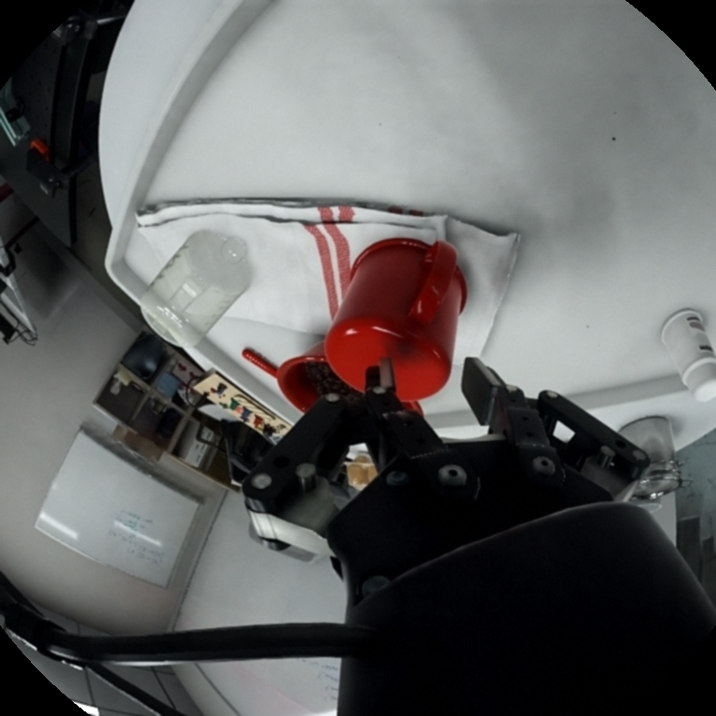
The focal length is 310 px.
nearer jaws the red mug at (391, 304) vs the clear measuring cup:
the red mug
measured fingertip distance to the spot at pixel (222, 214):
20.7cm
gripper approach distance the spot at pixel (481, 296):
7.4cm
jaws-to-spot at pixel (514, 134) translation:
right 5.0cm, up 14.0cm and forward 1.5cm
the spot at pixel (481, 296) alignment move from the gripper axis:
right 5.6cm and up 3.0cm
